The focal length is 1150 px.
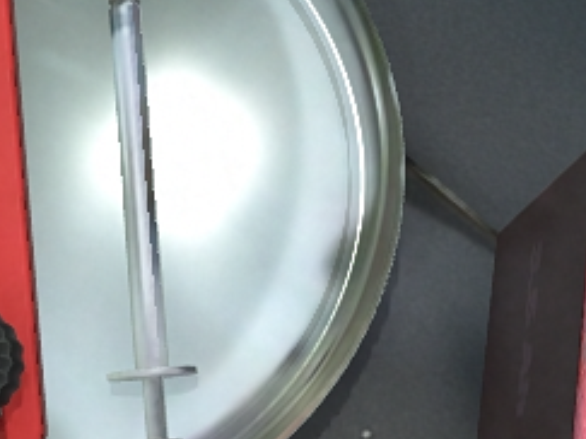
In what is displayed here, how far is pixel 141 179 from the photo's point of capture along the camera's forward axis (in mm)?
226

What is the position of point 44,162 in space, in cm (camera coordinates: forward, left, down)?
(23.4, 4.9, -1.1)

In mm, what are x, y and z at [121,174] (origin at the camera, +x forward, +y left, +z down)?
(228, 33, -9)

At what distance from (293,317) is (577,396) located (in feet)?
0.257

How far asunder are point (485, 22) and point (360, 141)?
39 millimetres

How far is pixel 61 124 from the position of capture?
23.5 cm

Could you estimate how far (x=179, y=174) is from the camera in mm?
235

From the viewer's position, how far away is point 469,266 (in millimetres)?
237

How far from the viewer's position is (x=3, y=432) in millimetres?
213

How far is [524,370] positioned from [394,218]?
1.71 inches

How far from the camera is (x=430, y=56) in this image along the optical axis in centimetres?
24.6

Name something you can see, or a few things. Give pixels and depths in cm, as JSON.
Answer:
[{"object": "syringe", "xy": [141, 281], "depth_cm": 22.2}]

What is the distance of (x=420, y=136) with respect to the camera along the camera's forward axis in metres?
0.242

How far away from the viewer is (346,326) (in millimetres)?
228

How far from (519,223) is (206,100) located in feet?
0.226
